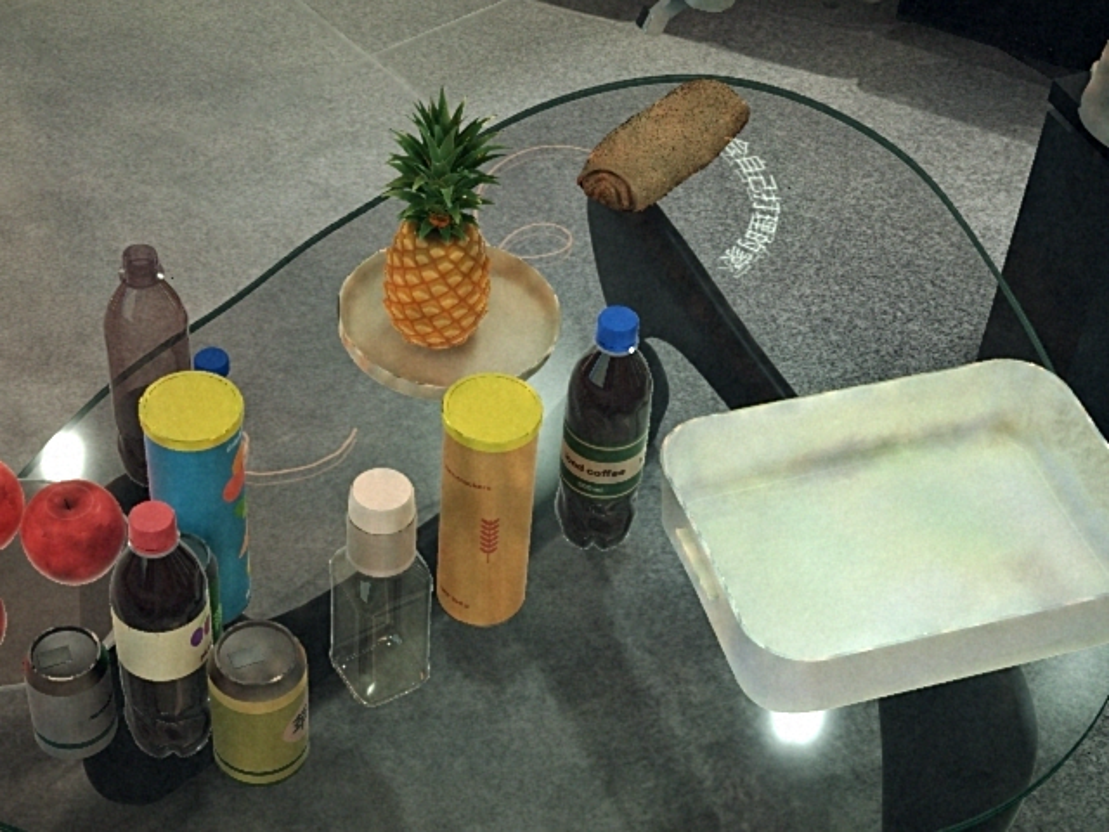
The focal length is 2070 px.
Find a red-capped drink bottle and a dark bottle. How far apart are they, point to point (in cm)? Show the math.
Red-capped drink bottle: pixel (170, 574), depth ≈ 133.0 cm
Dark bottle: pixel (596, 496), depth ≈ 156.6 cm
Gap in the image plane ≈ 28.2 cm
Depth gap = 156.6 − 133.0 = 23.6 cm
Total distance = √(gap in the image plane² + depth gap²) = √(28.2² + 23.6²) = 36.8 cm
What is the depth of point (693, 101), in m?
1.984
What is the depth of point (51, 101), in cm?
261.9
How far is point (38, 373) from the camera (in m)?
2.275
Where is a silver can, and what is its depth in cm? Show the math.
Position in the image: (59, 715)
Edge pixels: (60, 626), (79, 759)
Span in the image = √((79 − 60)² + (759 − 626)²) = 134 px
Actual span ≈ 9.7 cm
Depth = focal length × actual span ÷ span in the image = 2070 × 9.7 ÷ 134 = 149.8 cm
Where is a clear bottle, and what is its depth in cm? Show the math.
Position in the image: (387, 611)
Edge pixels: (331, 587), (432, 587)
Span in the image = 432 − 331 = 101 px
Actual span ≈ 7.3 cm
Depth = focal length × actual span ÷ span in the image = 2070 × 7.3 ÷ 101 = 149.6 cm
